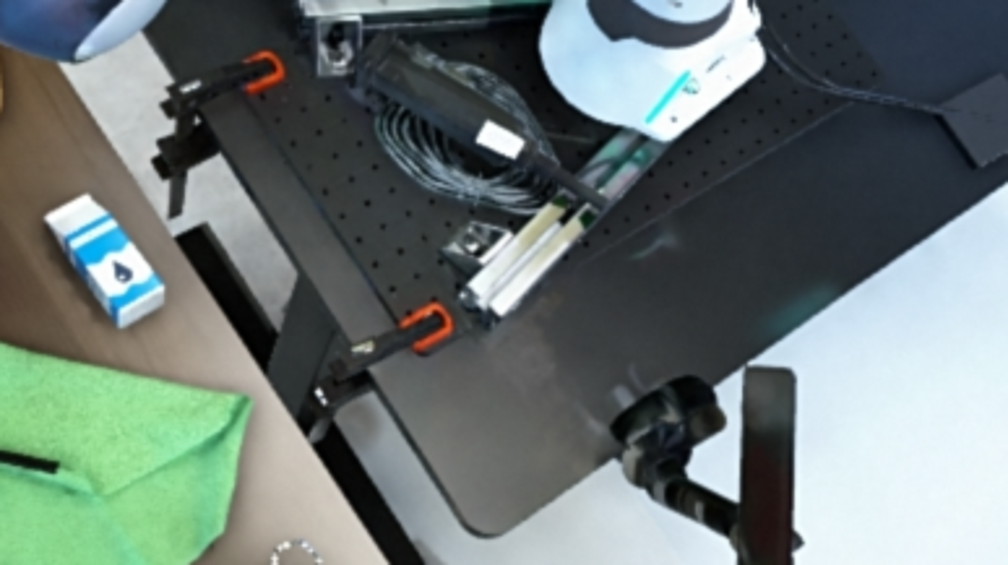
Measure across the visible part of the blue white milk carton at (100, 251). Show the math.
Actual span ≈ 10.7 cm
Endpoints: (67, 206), (147, 315)
Span in the image = √((147 - 67)² + (315 - 206)²) = 135 px
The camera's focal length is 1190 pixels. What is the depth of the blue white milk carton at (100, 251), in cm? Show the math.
Depth = focal length × actual span / span in the image = 1190 × 10.7 / 135 = 94.3 cm
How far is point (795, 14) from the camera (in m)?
1.23
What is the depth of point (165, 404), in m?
0.92
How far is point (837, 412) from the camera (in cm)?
197.9
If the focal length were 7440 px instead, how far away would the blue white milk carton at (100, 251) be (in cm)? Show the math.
Depth = focal length × actual span / span in the image = 7440 × 10.7 / 135 = 589.7 cm
